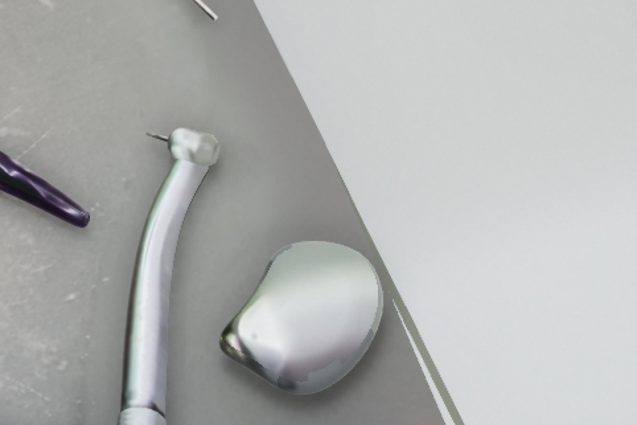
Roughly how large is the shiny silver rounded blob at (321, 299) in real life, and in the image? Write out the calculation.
Real size ≈ 5.6 cm
Endpoints: (267, 381), (354, 250)
Apparent size = sqrt((354 - 267)^2 + (381 - 250)^2) = 157 px
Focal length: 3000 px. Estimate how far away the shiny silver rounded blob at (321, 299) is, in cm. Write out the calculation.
Distance from the camera = focal length * real size / apparent size = 3000 * 5.6 / 157 = 107.0 cm
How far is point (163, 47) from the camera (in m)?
1.105
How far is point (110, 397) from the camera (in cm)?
104.8
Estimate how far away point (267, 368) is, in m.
1.030
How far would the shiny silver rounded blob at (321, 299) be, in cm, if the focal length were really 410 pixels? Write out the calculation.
Distance from the camera = focal length * real size / apparent size = 410 * 5.6 / 157 = 14.6 cm
